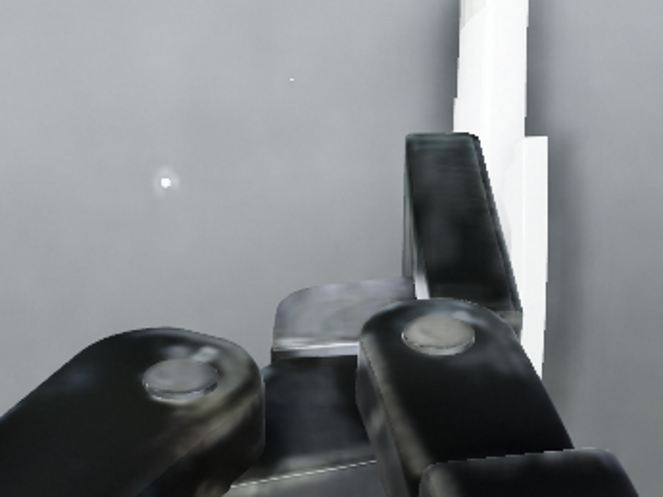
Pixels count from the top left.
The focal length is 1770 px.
Please tell me the depth of the spot at pixel (377, 432) as seen from the camera. (Unit: mm) Number only. 120
depth from camera for the spot at pixel (656, 425)
(Unit: mm) Number only. 250
In the actual world, the spot at pixel (279, 158) is how far from the spot at pixel (131, 275) (mm)? Number only. 26
Estimate depth: the spot at pixel (279, 158). (Unit: mm) Number only. 243
What distance is there between the spot at pixel (27, 137) and the spot at pixel (656, 425) (mm)? Number only. 97
Distance of the spot at pixel (131, 275) from the lens (mm)? Number only. 244
Looking at this photo, what's the depth of the spot at pixel (77, 346) (mm)? Number only. 246
